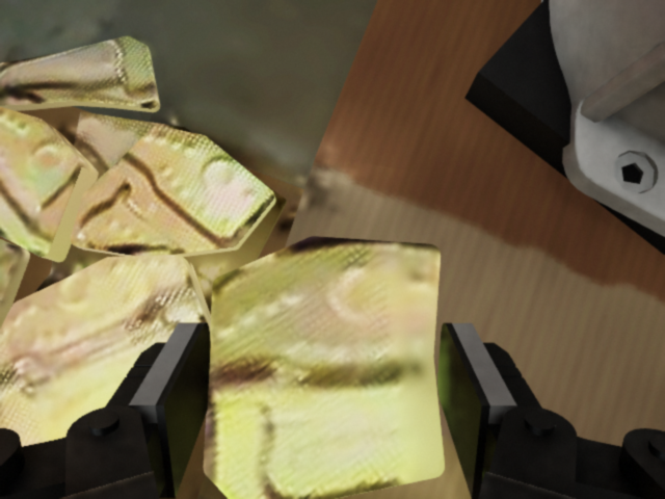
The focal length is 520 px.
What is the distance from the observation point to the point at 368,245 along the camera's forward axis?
0.141m

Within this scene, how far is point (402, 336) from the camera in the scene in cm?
13.5

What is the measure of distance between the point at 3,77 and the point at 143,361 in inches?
6.97

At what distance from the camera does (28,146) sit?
0.690 ft

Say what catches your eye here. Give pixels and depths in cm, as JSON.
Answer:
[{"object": "yellowish square block", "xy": [322, 371], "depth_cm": 13.4}]

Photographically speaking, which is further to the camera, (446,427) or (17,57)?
(17,57)

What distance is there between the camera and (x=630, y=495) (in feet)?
0.271

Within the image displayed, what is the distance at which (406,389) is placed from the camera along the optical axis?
0.132 meters

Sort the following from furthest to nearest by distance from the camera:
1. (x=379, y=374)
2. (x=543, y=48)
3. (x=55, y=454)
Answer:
(x=543, y=48) > (x=379, y=374) > (x=55, y=454)

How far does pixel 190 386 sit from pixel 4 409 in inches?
4.37

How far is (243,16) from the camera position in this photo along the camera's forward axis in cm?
24.3

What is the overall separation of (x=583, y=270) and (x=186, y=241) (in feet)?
0.530

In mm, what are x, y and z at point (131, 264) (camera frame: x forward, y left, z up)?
(195, 75, -6)

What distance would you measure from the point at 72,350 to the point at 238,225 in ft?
0.248

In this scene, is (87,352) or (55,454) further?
(87,352)

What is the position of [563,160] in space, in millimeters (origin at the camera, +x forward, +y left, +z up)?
(207, -91, 35)

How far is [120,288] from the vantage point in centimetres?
19.3

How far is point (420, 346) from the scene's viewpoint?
0.442ft
